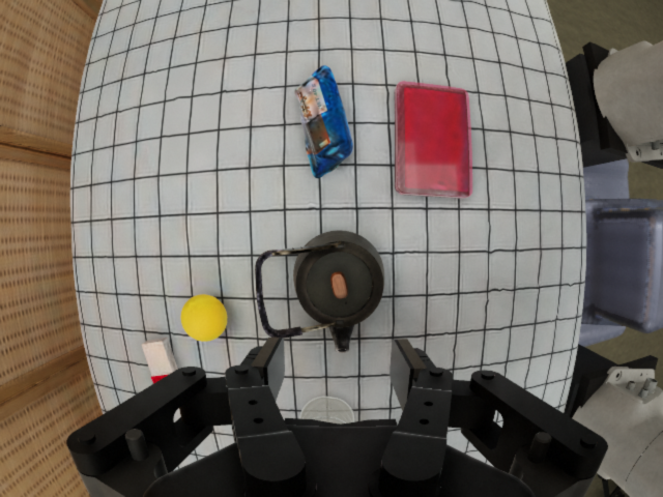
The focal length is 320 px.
**Question:** If I drew a straight line from the spot at <484, 307> to the yellow ball located at <211, 318>, how long would it be?
**Answer:** 30.2 centimeters

**Question:** Pick the nearer of the spot at <517, 445> and the yellow ball located at <211, 318>.
**Answer:** The spot at <517, 445>

**Question:** Please estimate how far the blue snack packet located at <318, 89> lies from the red flat case located at <444, 162>.
**Answer:** 15.0 centimeters

**Question:** Report the depth value at the black kettle located at <341, 238>.
**Answer:** 29.2 centimeters

**Question:** Which of the red flat case located at <444, 162> or the spot at <12, 360> is the shorter distance from the camera?
**Answer:** The red flat case located at <444, 162>

**Question:** Looking at this photo, would you say the spot at <595, 217> is nearer to the camera than the spot at <387, 197>?
**Answer:** No

**Question:** How far is the blue snack packet located at <318, 89> from where the picture was taken?
**Answer:** 29.0 centimeters

**Question:** The black lid located at <334, 280> vs the spot at <484, 307>: is the first one nearer the camera?
**Answer:** Yes

